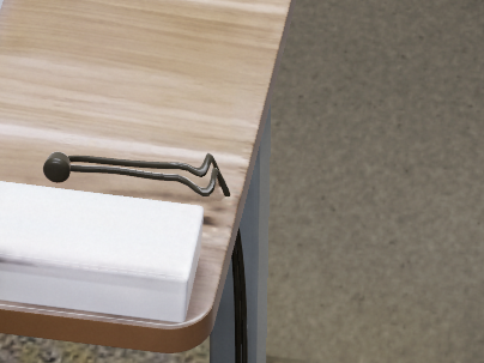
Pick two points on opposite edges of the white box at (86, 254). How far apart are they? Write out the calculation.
Actual size ≈ 8.0 cm
Edges: (79, 310), (94, 193)
Size in pixels = sqrt((94 - 79)^2 + (310 - 193)^2) = 118 px
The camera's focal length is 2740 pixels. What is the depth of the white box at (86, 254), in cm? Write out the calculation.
Depth = focal length * actual size / size in pixels = 2740 * 8.0 / 118 = 185.8 cm
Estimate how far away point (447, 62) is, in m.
3.36
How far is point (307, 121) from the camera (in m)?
3.27
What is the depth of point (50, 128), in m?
1.93
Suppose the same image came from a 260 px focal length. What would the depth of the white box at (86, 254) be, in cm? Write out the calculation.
Depth = focal length * actual size / size in pixels = 260 * 8.0 / 118 = 17.6 cm
